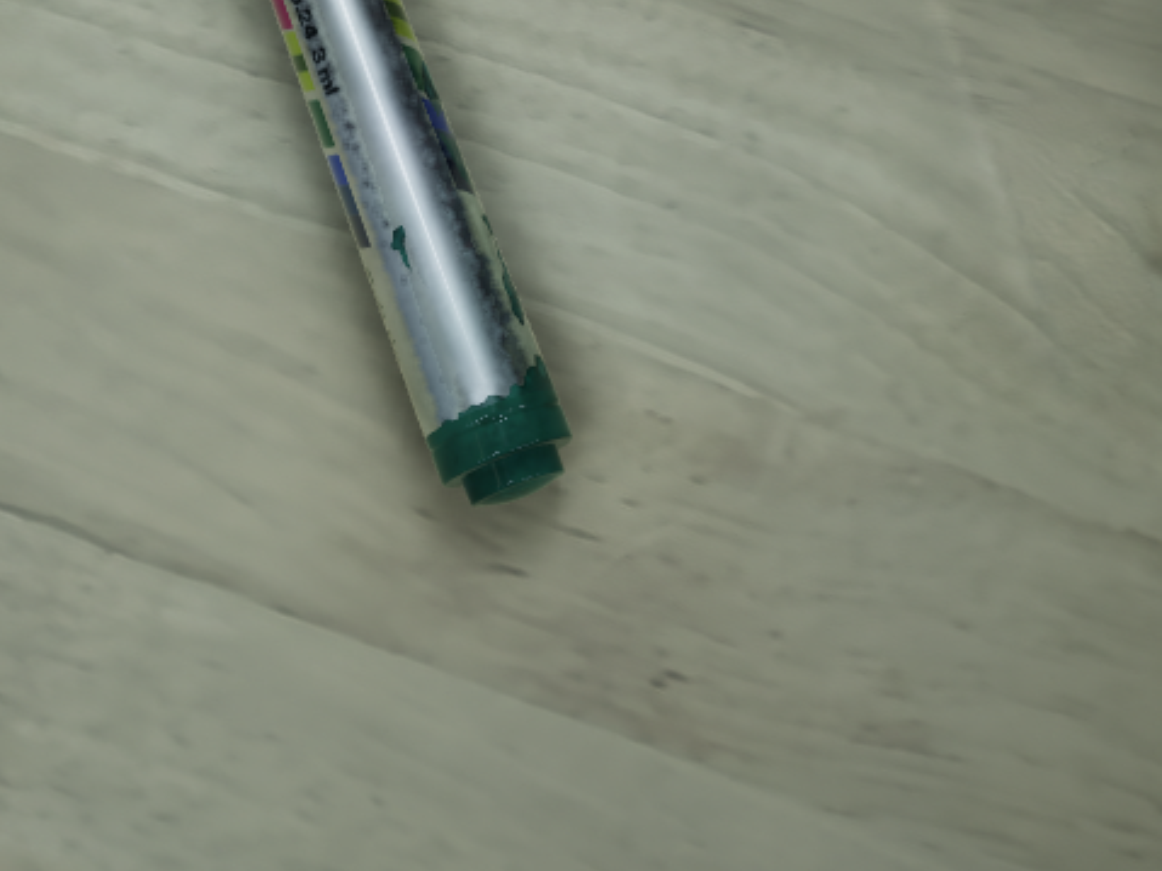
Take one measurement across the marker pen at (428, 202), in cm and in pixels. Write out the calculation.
Physical span ≈ 1.9 cm
Edge pixels: (352, 231), (475, 185)
Span in the image = sqrt((475 - 352)^2 + (231 - 185)^2) = 131 px
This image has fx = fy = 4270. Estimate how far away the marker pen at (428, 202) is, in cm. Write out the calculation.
Distance = focal length * physical span / span in the image = 4270 * 1.9 / 131 = 61.9 cm
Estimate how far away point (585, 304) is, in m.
0.610
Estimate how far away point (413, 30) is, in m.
0.619
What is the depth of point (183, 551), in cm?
60.4
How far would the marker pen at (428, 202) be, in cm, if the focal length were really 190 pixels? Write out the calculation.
Distance = focal length * physical span / span in the image = 190 * 1.9 / 131 = 2.8 cm
